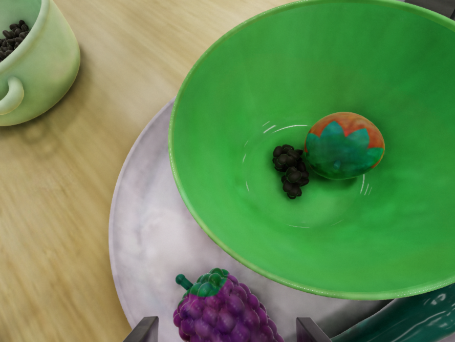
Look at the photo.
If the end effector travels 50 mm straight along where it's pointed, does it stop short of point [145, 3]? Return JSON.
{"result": true}

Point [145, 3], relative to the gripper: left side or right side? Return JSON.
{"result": "left"}

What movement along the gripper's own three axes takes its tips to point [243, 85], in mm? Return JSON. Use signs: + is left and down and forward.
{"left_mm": -12, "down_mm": -150, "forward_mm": 19}

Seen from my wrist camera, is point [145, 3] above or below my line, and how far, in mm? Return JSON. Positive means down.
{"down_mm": -311}

